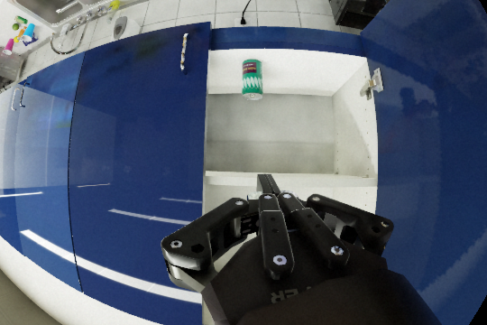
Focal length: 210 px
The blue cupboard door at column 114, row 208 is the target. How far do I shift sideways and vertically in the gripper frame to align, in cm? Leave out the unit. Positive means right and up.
(-31.0, -19.8)

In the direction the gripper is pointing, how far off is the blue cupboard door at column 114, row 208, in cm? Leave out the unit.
25.0

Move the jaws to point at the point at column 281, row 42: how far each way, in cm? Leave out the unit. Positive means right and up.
(11.2, 20.5)

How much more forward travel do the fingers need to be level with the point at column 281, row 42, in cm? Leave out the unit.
35.1

